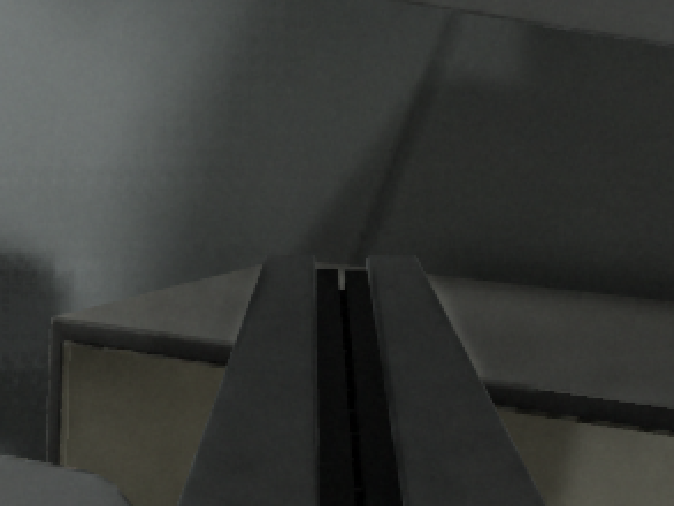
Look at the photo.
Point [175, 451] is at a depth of 235 mm.
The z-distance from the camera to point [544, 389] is 167 mm.
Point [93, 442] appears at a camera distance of 209 mm.
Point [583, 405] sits 166 mm from the camera.
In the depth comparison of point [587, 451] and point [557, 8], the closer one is point [557, 8].
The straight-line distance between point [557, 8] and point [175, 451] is 135 mm.
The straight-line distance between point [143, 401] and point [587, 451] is 85 mm.
